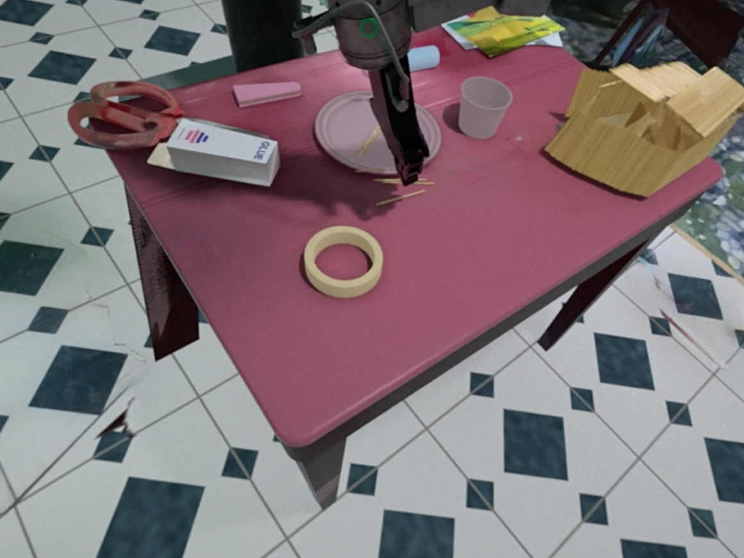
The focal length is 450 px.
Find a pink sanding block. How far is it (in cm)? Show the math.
Position in the image: (270, 93)
Opposite edges: (235, 96), (301, 92)
Apparent span = sqrt((301 - 235)^2 + (96 - 92)^2) = 66 px
Real span ≈ 8.0 cm
Distance = focal length * real span / apparent span = 450 * 8.0 / 66 = 54.5 cm
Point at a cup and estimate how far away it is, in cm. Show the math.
Position in the image: (479, 99)
Opposite edges: (483, 138), (487, 77)
Apparent span = sqrt((487 - 483)^2 + (138 - 77)^2) = 61 px
Real span ≈ 7.5 cm
Distance = focal length * real span / apparent span = 450 * 7.5 / 61 = 55.3 cm
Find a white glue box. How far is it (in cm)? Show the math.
Position in the image: (262, 163)
Opposite edges: (210, 176), (222, 128)
Apparent span = sqrt((222 - 210)^2 + (176 - 128)^2) = 49 px
Real span ≈ 5.1 cm
Distance = focal length * real span / apparent span = 450 * 5.1 / 49 = 46.8 cm
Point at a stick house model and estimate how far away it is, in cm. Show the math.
Position in the image: (679, 114)
Opposite edges: (576, 85), (711, 149)
Apparent span = sqrt((711 - 576)^2 + (149 - 85)^2) = 149 px
Real span ≈ 18.9 cm
Distance = focal length * real span / apparent span = 450 * 18.9 / 149 = 57.1 cm
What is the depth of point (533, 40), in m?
0.717
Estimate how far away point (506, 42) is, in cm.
70.1
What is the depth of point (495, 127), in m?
0.576
